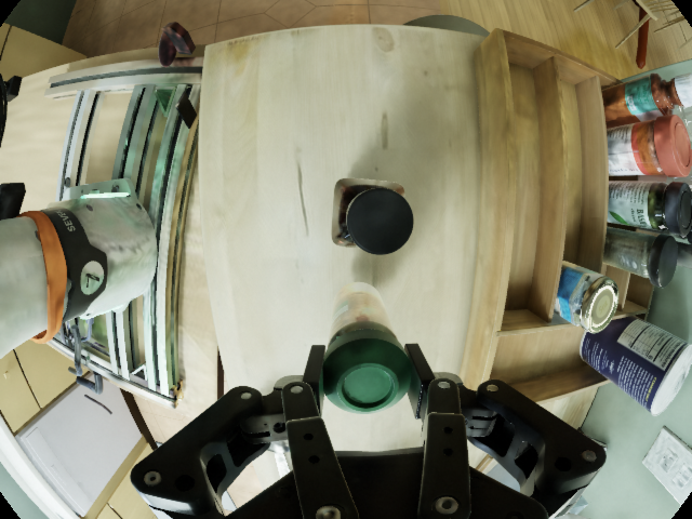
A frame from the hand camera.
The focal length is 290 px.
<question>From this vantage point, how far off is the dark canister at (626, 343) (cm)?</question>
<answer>19.3</answer>
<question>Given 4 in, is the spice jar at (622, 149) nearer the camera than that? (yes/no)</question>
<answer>No.</answer>
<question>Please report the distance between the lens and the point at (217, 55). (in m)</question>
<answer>0.214</answer>
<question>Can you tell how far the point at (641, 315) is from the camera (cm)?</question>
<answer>22.2</answer>
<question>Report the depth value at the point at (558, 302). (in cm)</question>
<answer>21.5</answer>
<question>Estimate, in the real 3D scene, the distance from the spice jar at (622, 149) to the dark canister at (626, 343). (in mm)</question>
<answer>200</answer>
